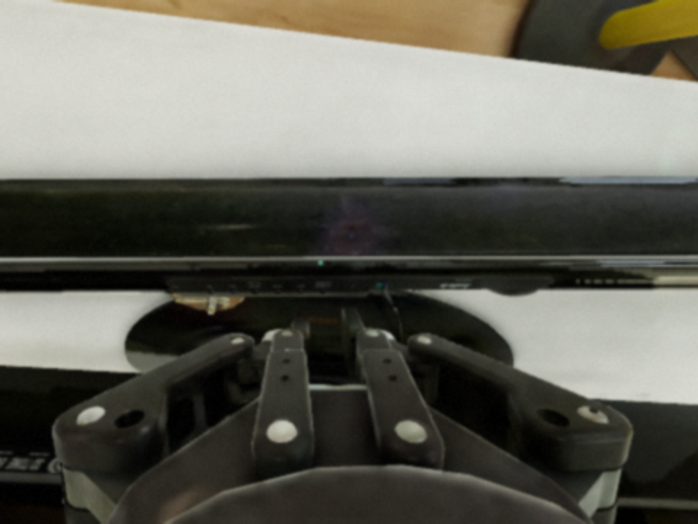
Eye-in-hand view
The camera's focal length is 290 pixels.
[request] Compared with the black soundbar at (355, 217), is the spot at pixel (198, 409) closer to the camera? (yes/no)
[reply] Yes.
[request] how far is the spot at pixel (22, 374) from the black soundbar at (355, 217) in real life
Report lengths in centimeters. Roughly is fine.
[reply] 32
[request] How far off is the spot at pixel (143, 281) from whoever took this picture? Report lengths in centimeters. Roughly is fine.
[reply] 15
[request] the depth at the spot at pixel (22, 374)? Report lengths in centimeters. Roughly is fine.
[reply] 21
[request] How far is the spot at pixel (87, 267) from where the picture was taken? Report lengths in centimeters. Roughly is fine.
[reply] 14
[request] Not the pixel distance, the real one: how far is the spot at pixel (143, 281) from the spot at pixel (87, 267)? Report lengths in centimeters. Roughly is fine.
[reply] 3
